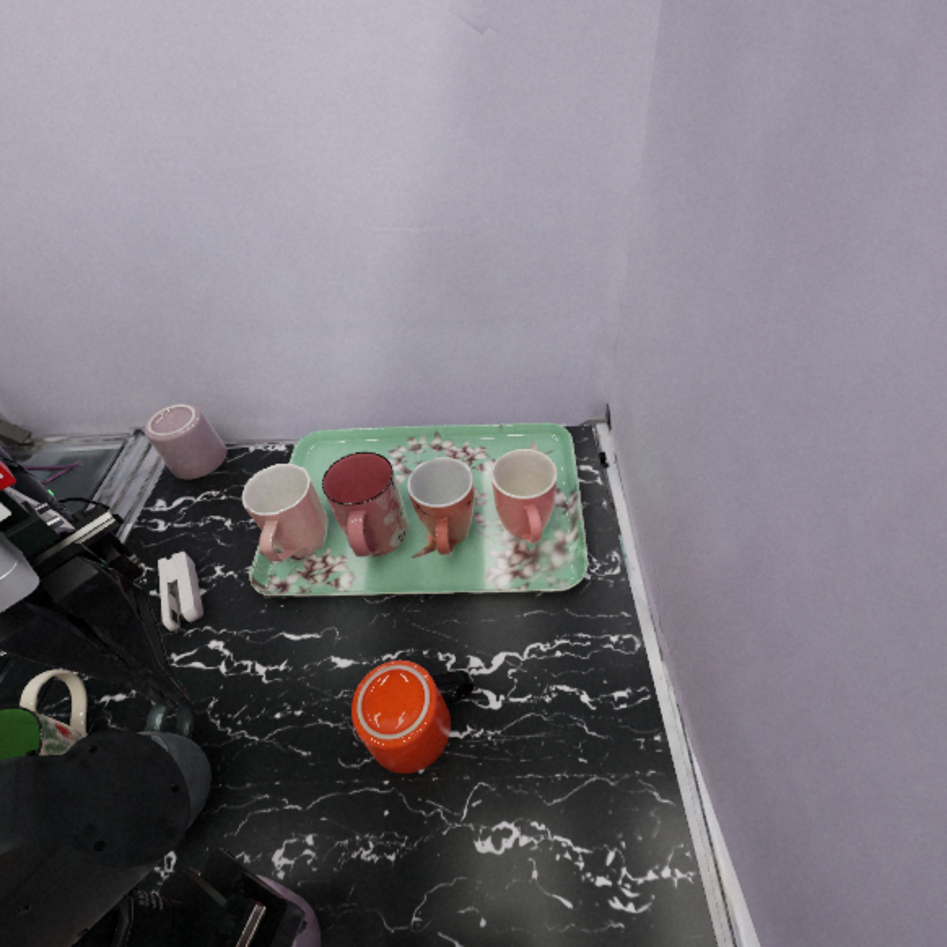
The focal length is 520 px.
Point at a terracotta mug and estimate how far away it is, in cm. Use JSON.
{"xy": [438, 506], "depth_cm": 62.0}
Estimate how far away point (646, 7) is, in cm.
51.1
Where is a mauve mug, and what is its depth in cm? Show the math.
Position in the image: (196, 438)
Opposite edges: (162, 408), (208, 473)
Span in pixels = sqrt((208 - 162)^2 + (473 - 408)^2) = 80 px
Physical span: about 11.6 cm
Distance = focal length * physical span / span in pixels = 520 * 11.6 / 80 = 75.4 cm
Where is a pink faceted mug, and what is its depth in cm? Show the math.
Position in the image: (300, 532)
Opposite edges: (268, 468), (303, 556)
Span in pixels = sqrt((303 - 268)^2 + (556 - 468)^2) = 95 px
Physical span: about 12.4 cm
Distance = focal length * physical span / span in pixels = 520 * 12.4 / 95 = 67.9 cm
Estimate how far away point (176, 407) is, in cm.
80.5
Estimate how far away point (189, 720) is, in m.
0.548
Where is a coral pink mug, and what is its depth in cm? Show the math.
Position in the image: (534, 492)
Opposite edges: (523, 449), (523, 538)
Span in pixels = 538 - 449 = 89 px
Physical span: about 11.7 cm
Distance = focal length * physical span / span in pixels = 520 * 11.7 / 89 = 68.4 cm
